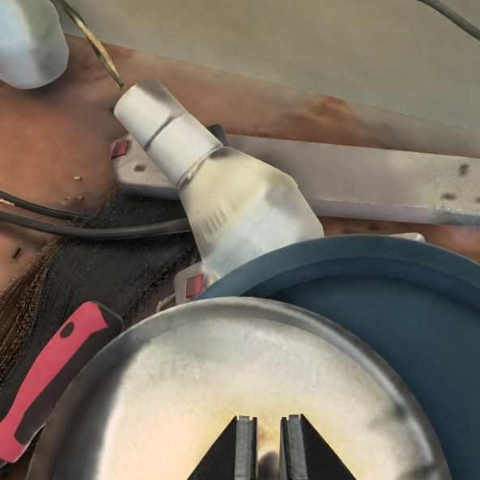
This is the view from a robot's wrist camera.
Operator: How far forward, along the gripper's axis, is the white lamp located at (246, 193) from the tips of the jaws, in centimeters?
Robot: ~13 centimeters
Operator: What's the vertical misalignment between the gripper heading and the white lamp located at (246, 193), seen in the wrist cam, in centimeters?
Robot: up 4 centimeters
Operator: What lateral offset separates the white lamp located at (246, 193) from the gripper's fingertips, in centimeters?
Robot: left 1 centimeter
